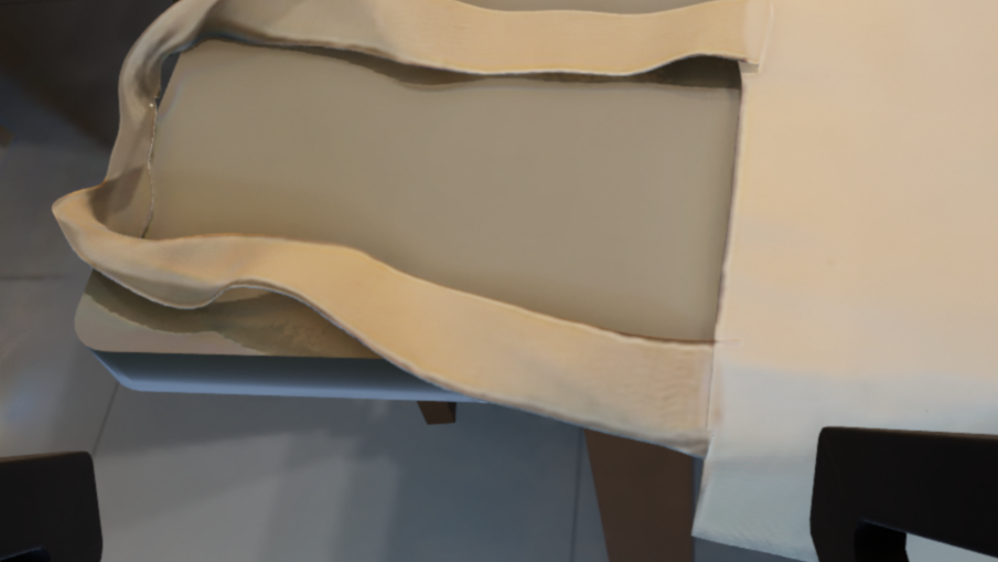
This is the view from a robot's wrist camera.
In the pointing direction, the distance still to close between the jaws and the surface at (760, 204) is 0.15 m.
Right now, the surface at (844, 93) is 0.20 m from the gripper tips.
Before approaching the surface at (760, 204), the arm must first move 0.07 m right and 0.01 m up.
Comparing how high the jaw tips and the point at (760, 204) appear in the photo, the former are lower.
